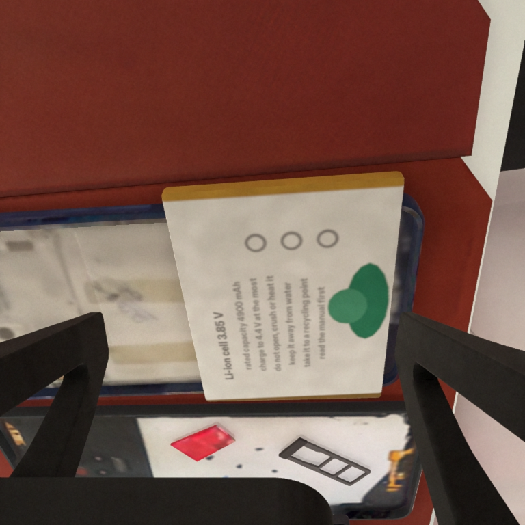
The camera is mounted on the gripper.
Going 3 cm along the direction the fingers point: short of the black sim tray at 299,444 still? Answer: yes
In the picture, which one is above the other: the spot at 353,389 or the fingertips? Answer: the fingertips
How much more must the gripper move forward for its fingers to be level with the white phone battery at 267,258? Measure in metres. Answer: 0.017 m
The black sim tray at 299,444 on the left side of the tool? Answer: no
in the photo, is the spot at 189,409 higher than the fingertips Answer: no
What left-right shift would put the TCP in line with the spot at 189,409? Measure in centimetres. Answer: left: 2.6 cm
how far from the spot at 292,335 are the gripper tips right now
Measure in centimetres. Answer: 3.0 cm
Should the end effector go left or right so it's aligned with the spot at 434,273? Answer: right
